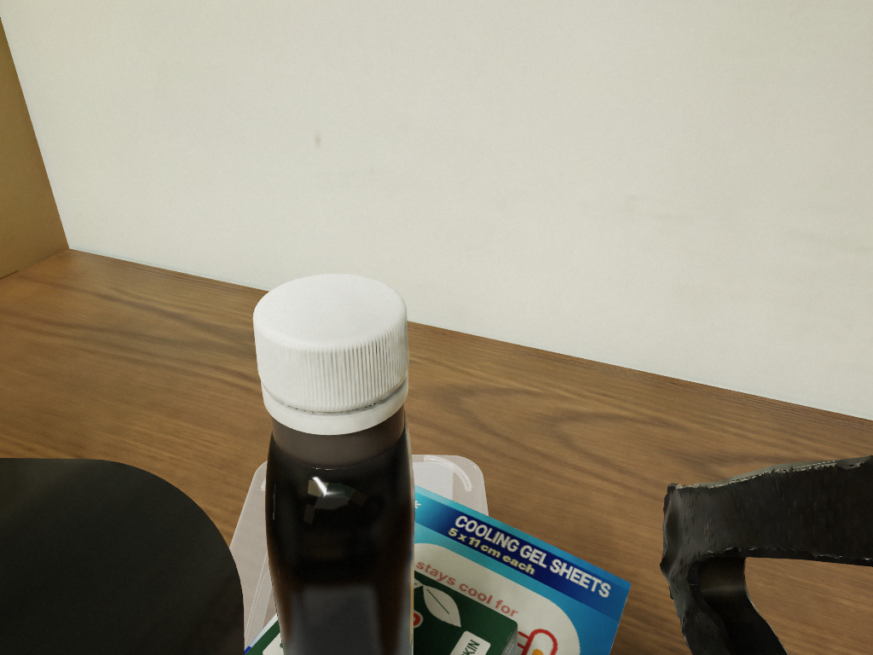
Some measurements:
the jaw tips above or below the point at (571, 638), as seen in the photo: above
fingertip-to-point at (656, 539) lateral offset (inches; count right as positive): 5.9
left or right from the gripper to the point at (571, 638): right
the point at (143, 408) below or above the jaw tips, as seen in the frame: above
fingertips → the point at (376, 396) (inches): 1.1
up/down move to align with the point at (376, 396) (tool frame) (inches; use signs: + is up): 0.7
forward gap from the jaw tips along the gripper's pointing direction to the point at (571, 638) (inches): 4.6
